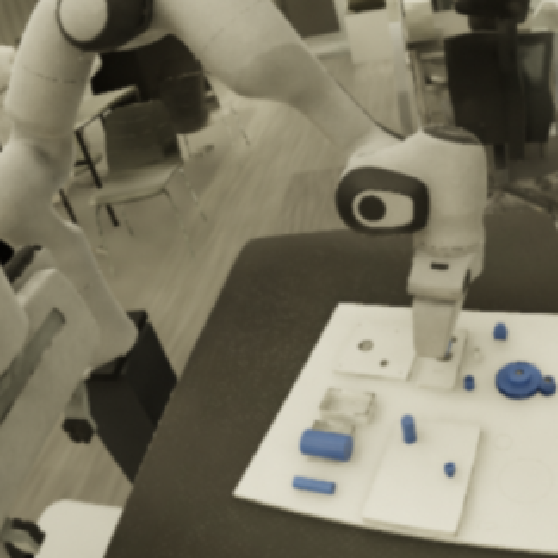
Prompt: Quick one: depth of the grey chair near x=162, y=185?
A. 416.6 centimetres
B. 687.8 centimetres
C. 252.3 centimetres
D. 1135.5 centimetres
Response: C. 252.3 centimetres

Prompt: What's the camera depth reading for the white task board near x=410, y=491?
A. 59.0 centimetres
B. 124.8 centimetres
Response: A. 59.0 centimetres

Prompt: need distance the grey chair near x=162, y=185 to the office chair near x=489, y=93
A. 97.0 centimetres
B. 148.5 centimetres
Response: B. 148.5 centimetres

Prompt: So how much further back is the office chair near x=489, y=93 than the spot at pixel x=378, y=531, then?
A. 72.2 centimetres
B. 150.1 centimetres
Response: B. 150.1 centimetres

Prompt: Quick one: depth of the spot at pixel x=185, y=421?
A. 42.2 centimetres
B. 79.8 centimetres
C. 22.3 centimetres
Response: B. 79.8 centimetres

Prompt: Depth reading at the spot at pixel x=403, y=372?
A. 133.9 centimetres
B. 75.2 centimetres
Response: B. 75.2 centimetres

Prompt: Please report the distance between the lens and the spot at pixel x=272, y=505.
A. 31.4 centimetres
B. 131.0 centimetres
C. 267.5 centimetres
D. 64.1 centimetres
Response: D. 64.1 centimetres

